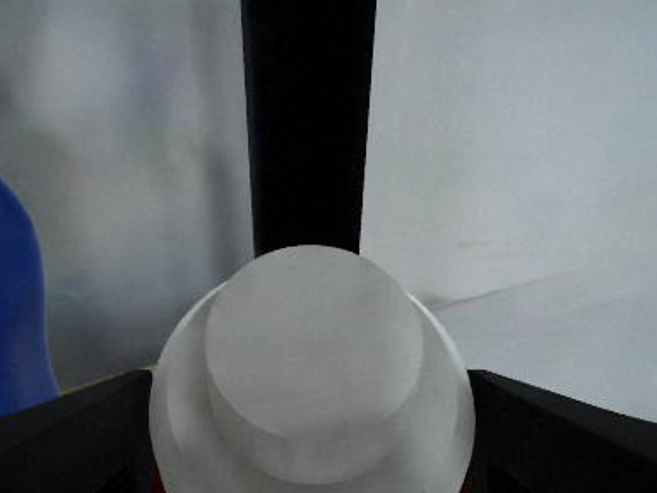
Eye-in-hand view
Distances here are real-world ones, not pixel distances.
Input: Compute the norm of the vector from the spot at pixel (x=182, y=213) to the spot at pixel (x=295, y=9). Tell me briefly.
Output: Around 14.1 centimeters.
Input: In the actual world, the spot at pixel (x=483, y=127) is how far from the spot at pixel (x=538, y=112)? Tell me briefly.
Output: Straight line: 3.9 centimeters.
Input: how far is the spot at pixel (x=543, y=399) from the spot at pixel (x=55, y=216) in real life
Tell me briefly.
Output: Estimated: 32.8 centimeters.
Input: So how far away from us is the spot at pixel (x=538, y=112) in this picture? Tell me briefly.
Output: Somewhere near 44.8 centimeters.
Input: Which one's nearer, the spot at pixel (x=55, y=216) or the spot at pixel (x=543, y=399)? Tell me briefly.
Output: The spot at pixel (x=543, y=399) is nearer the lens.
Input: Give me the depth of the spot at pixel (x=483, y=127). Tell me briefly.
Output: I'd say 43.9 centimeters.
Input: is the spot at pixel (x=182, y=213) closer than 24 centimeters to the camera
Output: no
Input: Along the viewing direction, how far away is the spot at pixel (x=575, y=442)? Tell me briefly.
Output: About 6.7 centimeters from the camera.
